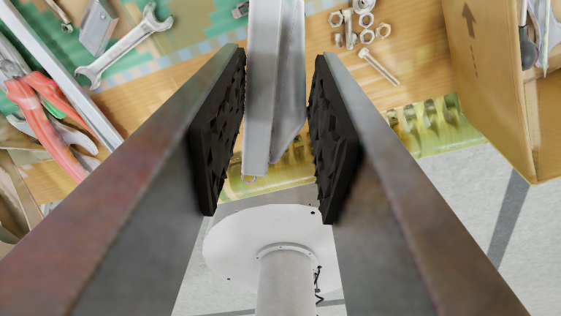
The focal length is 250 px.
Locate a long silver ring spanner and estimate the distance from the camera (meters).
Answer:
[59,73], 0.221 meters

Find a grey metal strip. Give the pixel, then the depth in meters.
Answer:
(262, 115), 0.088 meters

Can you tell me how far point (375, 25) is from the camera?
0.703 feet

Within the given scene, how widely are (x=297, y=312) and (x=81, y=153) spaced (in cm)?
53.7

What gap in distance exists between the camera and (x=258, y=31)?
0.234 ft

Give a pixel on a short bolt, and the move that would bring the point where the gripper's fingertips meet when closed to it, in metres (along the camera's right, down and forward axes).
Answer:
[348,23], offset (0.057, -0.086, 0.120)

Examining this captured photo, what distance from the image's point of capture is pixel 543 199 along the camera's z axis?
3.125ft

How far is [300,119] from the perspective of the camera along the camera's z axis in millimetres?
93

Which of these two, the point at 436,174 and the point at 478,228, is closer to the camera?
the point at 436,174

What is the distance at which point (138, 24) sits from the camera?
0.214 meters

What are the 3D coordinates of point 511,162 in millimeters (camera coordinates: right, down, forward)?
(171, 4, 184)

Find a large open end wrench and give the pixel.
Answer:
[73, 137]

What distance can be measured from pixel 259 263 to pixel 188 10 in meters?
0.702

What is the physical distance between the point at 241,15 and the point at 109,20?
0.359ft

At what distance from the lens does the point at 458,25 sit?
0.178 metres

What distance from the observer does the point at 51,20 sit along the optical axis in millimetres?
218

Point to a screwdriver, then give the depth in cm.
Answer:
[544, 67], 19.6 cm

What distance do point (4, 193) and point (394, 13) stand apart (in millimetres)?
456

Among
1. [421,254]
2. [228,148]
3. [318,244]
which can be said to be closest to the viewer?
[421,254]

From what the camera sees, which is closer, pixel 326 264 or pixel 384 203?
pixel 384 203

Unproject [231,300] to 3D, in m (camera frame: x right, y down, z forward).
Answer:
(-0.307, 0.897, 1.562)

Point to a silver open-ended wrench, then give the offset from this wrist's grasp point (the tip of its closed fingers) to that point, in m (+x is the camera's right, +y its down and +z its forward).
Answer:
(124, 44), offset (-0.141, -0.077, 0.137)

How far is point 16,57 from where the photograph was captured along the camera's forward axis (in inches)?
8.75
